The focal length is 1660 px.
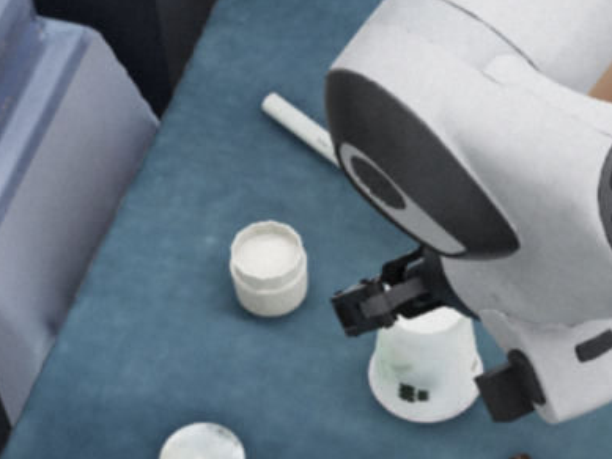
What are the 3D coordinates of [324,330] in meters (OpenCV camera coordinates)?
(0.013, 0.068, 1.109)

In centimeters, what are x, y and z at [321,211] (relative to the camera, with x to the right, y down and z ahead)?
(1.1, -1.3, 117.1)

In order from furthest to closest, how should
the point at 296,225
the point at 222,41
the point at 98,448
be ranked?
1. the point at 222,41
2. the point at 296,225
3. the point at 98,448

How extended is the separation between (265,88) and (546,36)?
1.857 feet

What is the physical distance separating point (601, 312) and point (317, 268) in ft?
1.45

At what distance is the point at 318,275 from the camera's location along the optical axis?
3.730 ft

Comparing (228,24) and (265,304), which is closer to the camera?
(265,304)

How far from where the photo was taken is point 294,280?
1098mm

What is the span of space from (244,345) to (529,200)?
45.5 cm

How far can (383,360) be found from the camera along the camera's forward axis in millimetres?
1046

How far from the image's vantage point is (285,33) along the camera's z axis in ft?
4.19

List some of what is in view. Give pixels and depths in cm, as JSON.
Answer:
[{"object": "white container", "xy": [282, 286], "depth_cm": 109.3}]

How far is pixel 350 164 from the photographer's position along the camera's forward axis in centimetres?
72.7

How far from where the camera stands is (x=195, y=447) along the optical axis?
1041mm

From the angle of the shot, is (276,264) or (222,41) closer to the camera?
(276,264)

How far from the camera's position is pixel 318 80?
1.25 meters

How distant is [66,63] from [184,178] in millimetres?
205

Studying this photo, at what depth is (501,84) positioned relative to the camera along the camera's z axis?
68.0 cm
